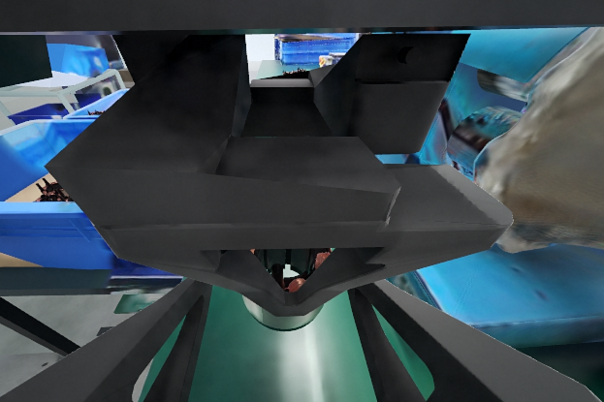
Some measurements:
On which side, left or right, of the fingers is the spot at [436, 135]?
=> Right
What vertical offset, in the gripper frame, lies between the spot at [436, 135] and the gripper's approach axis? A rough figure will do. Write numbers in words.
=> Five centimetres up
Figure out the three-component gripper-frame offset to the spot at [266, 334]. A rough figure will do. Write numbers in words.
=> One centimetre to the left, nine centimetres down and two centimetres forward
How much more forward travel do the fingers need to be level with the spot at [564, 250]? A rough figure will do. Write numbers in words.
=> Four centimetres
